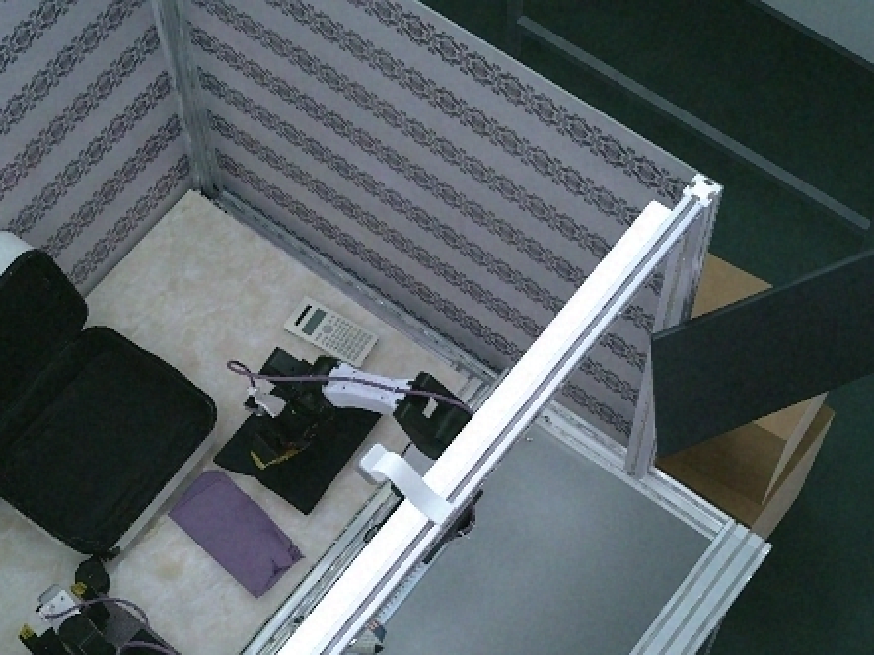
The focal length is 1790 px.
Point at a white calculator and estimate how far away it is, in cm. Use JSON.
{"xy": [348, 340], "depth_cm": 341.4}
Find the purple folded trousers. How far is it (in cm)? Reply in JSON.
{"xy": [219, 502], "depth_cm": 326.9}
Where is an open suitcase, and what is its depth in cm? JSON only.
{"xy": [34, 393], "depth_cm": 328.0}
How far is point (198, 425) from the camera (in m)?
3.337
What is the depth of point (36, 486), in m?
3.289
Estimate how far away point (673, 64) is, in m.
4.646
